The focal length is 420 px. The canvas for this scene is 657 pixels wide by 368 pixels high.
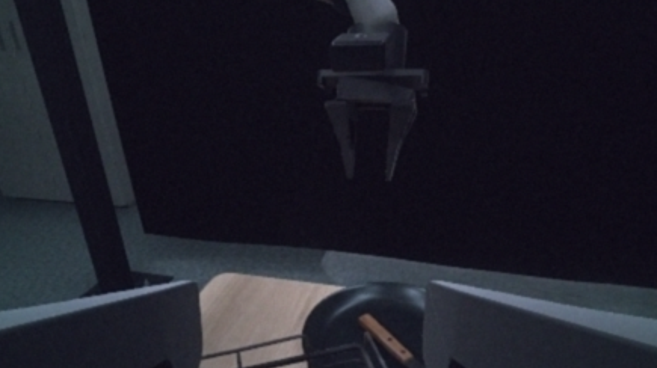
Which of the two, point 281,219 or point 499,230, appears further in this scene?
point 281,219

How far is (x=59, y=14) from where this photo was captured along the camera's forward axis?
49.97 inches

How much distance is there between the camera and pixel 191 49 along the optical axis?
1417 millimetres

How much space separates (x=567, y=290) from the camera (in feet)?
5.17

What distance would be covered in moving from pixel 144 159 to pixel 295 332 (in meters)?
1.33

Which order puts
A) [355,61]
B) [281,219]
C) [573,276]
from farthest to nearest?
1. [281,219]
2. [573,276]
3. [355,61]

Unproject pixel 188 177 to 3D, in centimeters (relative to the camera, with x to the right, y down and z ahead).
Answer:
(-54.0, -2.6, 160.1)

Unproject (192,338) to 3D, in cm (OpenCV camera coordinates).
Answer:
(-2.3, 2.6, 6.9)

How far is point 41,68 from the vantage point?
50.29 inches

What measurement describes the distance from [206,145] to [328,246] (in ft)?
1.94

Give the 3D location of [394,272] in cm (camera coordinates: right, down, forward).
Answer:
(27.4, 36.5, 172.7)

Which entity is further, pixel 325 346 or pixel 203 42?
pixel 203 42

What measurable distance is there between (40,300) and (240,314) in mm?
1476

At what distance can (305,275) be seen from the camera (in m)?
1.73

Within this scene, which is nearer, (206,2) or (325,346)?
(325,346)

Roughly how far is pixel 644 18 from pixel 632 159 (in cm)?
36.5

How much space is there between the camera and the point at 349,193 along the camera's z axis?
1471 millimetres

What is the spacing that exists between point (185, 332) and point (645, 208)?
4.865 ft

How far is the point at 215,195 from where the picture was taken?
1606 mm

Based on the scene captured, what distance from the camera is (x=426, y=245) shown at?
1.46 meters

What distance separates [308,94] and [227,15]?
353mm

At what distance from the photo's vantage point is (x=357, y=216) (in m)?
1.50

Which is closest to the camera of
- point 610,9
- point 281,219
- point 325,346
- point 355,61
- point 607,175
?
point 355,61
